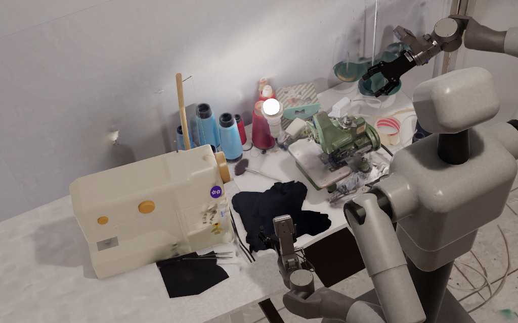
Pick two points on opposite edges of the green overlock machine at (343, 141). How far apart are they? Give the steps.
Real span ≈ 25.1 cm
Edge pixels: (304, 175), (366, 122)
Span in the image = √((366 - 304)² + (175 - 122)²) = 82 px
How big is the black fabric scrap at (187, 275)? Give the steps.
Real span ≈ 16.9 cm
Edge pixels: (166, 288), (217, 259)
Span in the image = √((217 - 166)² + (288 - 259)²) = 59 px
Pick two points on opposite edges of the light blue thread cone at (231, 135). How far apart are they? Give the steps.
Real span ≈ 6.6 cm
Edge pixels: (219, 139), (239, 134)
Span in the image = √((239 - 219)² + (139 - 134)²) = 21 px
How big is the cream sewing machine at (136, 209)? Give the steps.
Real span ≈ 39.6 cm
Edge pixels: (80, 225), (223, 186)
Span in the image = √((223 - 80)² + (225 - 186)²) = 148 px
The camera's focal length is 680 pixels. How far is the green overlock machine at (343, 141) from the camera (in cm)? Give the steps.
Distance = focal length × real span / span in the image = 680 × 25.1 / 82 = 208.1 cm
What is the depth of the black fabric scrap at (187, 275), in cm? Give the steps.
Distance = focal length × real span / span in the image = 680 × 16.9 / 59 = 194.8 cm
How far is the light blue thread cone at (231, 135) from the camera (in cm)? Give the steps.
Distance = focal length × real span / span in the image = 680 × 6.6 / 21 = 213.7 cm
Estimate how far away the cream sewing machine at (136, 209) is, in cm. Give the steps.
Distance = focal length × real span / span in the image = 680 × 39.6 / 148 = 181.9 cm
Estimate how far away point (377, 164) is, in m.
2.15
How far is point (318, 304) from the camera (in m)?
1.62
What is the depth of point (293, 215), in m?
2.05
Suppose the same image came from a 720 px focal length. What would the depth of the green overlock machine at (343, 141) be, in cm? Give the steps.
Distance = focal length × real span / span in the image = 720 × 25.1 / 82 = 220.4 cm
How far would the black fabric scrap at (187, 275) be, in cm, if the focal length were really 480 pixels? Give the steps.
Distance = focal length × real span / span in the image = 480 × 16.9 / 59 = 137.5 cm
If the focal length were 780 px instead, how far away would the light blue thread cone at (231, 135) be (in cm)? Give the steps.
Distance = focal length × real span / span in the image = 780 × 6.6 / 21 = 245.1 cm
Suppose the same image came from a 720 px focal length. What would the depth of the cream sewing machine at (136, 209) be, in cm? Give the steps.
Distance = focal length × real span / span in the image = 720 × 39.6 / 148 = 192.6 cm
